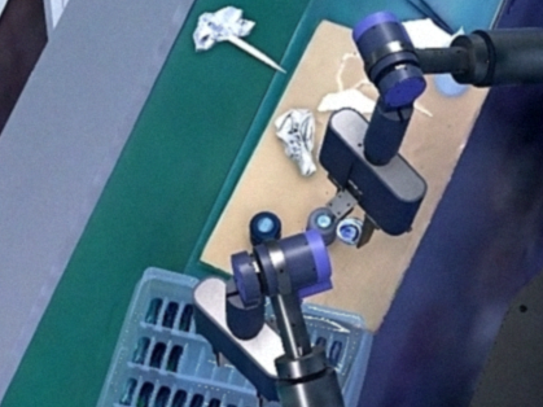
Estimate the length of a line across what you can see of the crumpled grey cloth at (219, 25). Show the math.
Real size ≈ 7.7 cm
Edges: (193, 36), (242, 17)
Size in pixels = √((242 - 193)² + (36 - 17)²) = 53 px
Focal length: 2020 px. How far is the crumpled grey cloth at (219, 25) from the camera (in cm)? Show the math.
Distance from the camera = focal length · real size / size in pixels = 2020 · 7.7 / 53 = 293.5 cm
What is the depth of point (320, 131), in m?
2.85
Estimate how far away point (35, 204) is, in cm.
146.6
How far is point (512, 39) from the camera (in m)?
2.49
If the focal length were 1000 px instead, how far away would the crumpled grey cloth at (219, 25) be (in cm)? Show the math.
Distance from the camera = focal length · real size / size in pixels = 1000 · 7.7 / 53 = 145.3 cm
